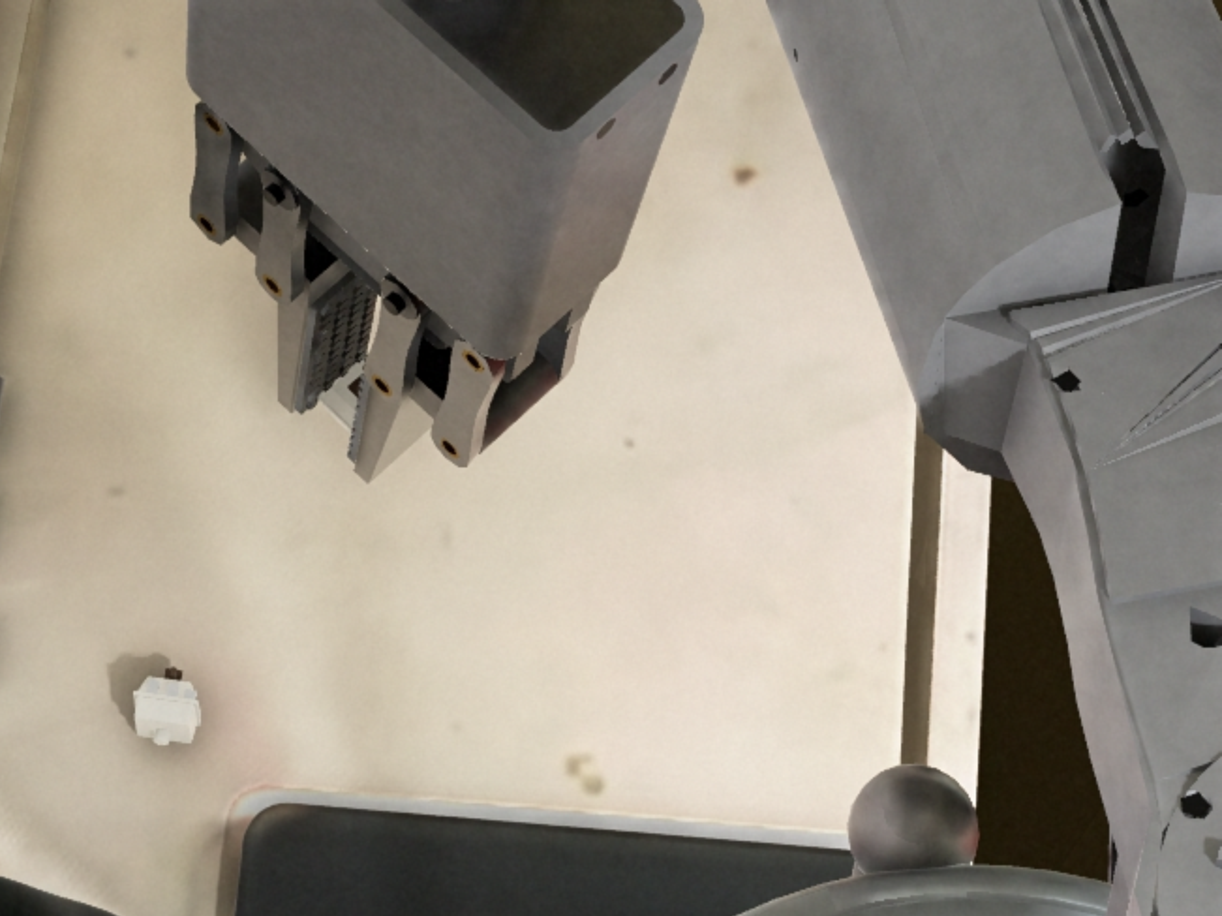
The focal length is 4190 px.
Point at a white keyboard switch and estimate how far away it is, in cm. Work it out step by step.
Position in the image: (177, 710)
Edges: (164, 677), (169, 741)
Size in the image = sqrt((169 - 164)**2 + (741 - 677)**2) = 64 px
Actual size ~ 1.5 cm
Depth = focal length * actual size / size in the image = 4190 * 1.5 / 64 = 98.2 cm
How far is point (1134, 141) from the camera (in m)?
0.541
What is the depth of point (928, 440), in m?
1.058
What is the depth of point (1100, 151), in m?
0.532
